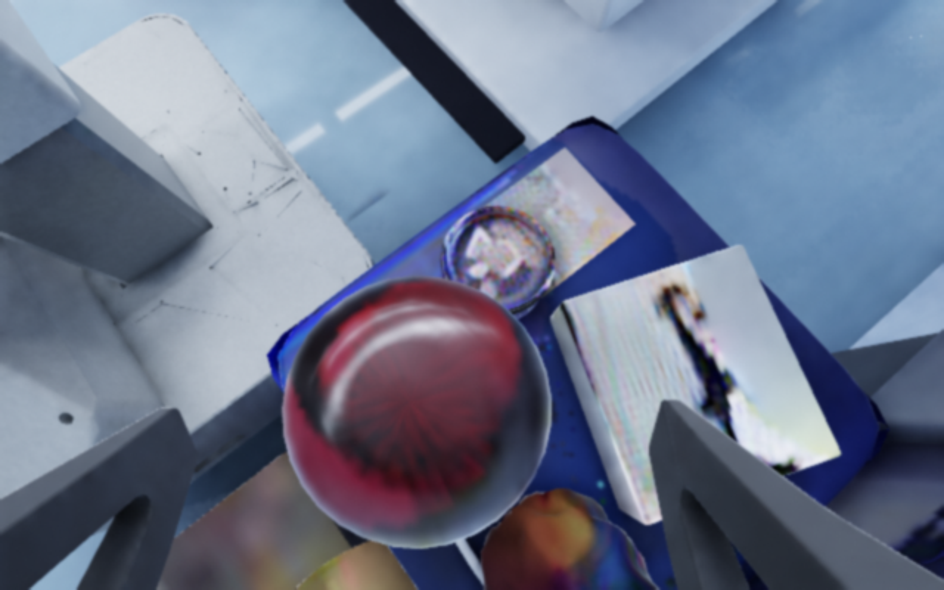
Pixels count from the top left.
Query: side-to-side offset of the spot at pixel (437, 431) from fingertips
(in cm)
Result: 0.2 right
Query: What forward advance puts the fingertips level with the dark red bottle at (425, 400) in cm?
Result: 1.7
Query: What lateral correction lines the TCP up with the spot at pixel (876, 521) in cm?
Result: 22.6 right
